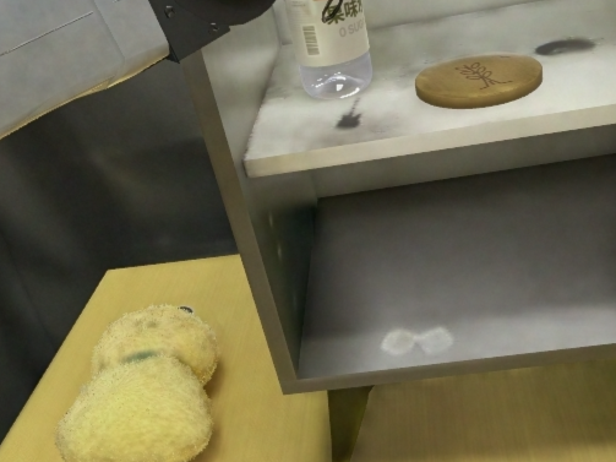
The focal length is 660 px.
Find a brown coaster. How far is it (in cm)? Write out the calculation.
Position in the image: (507, 81)
Opposite edges: (415, 88), (542, 72)
Size in pixels = √((542 - 415)² + (88 - 72)²) = 128 px
Actual size ≈ 9.4 cm
Distance from the camera = focal length × actual size / size in pixels = 660 × 9.4 / 128 = 48.5 cm
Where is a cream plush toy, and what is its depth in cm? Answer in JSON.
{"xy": [141, 422], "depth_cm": 61.8}
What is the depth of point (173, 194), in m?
1.079
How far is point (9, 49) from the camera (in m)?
0.206
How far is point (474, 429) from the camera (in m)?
0.632
